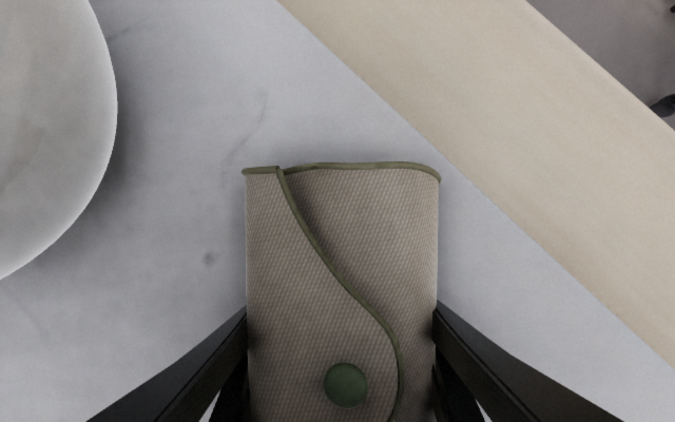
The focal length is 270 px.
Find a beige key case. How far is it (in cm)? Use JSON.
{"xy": [315, 332], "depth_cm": 7.6}
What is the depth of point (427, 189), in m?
0.082
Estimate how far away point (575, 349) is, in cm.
10.0
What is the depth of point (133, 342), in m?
0.116
